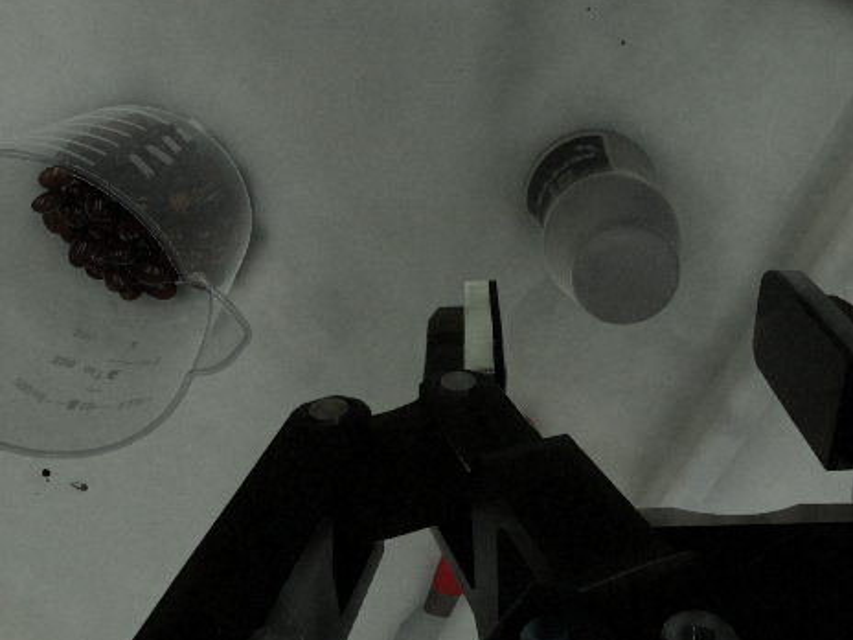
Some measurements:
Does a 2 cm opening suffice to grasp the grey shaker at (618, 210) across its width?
No
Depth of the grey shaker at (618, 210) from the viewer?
21 cm
